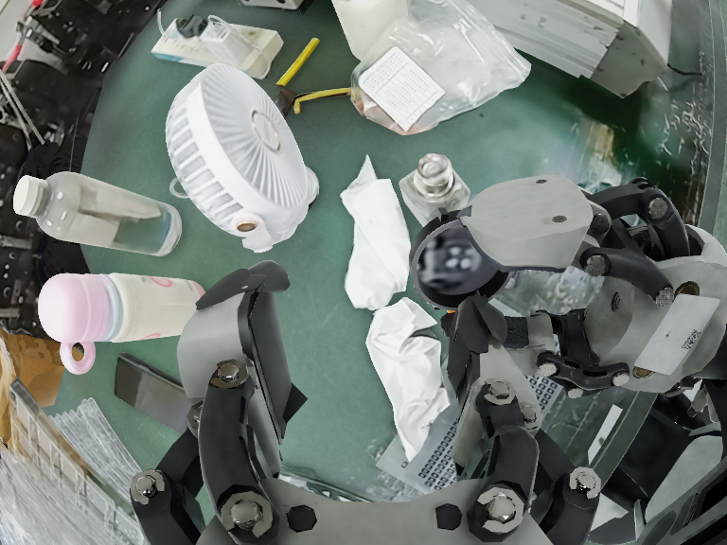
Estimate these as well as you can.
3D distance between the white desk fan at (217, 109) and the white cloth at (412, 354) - 11.0 inches
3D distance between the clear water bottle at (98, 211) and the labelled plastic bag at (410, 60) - 14.1 inches
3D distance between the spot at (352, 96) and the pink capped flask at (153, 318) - 12.5 inches
